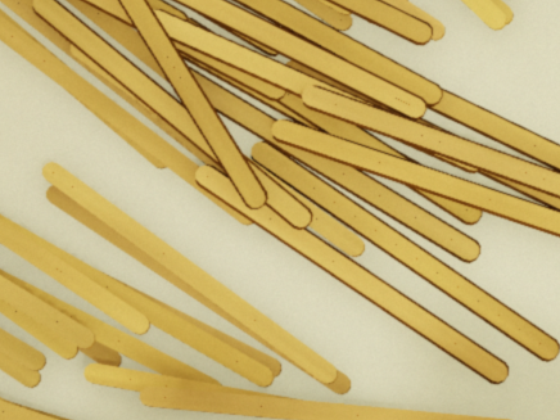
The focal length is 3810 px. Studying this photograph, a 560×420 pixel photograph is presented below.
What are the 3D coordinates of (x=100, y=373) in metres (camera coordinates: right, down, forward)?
(-0.050, 0.046, 1.075)

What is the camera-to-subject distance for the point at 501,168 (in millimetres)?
1065

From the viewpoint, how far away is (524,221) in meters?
1.06

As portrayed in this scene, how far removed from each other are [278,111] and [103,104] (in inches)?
2.01

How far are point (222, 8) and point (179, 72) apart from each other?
24 mm

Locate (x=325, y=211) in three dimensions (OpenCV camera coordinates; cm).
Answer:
(1.3, 0.0, 107.8)

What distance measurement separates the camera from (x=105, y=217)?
1089 mm

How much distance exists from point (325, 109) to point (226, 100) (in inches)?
1.21

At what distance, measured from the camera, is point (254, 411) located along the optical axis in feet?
3.49

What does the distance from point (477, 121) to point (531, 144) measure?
1.7 centimetres

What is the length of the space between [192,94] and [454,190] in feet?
0.26

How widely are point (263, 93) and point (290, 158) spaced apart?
0.02 meters

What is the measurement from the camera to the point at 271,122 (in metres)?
1.08

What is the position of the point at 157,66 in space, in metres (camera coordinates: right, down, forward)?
(-0.035, -0.041, 1.097)

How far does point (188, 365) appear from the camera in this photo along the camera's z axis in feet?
3.52

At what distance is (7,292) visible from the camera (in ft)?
3.56

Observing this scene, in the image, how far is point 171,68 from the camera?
1086 millimetres

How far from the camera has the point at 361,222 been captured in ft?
3.52
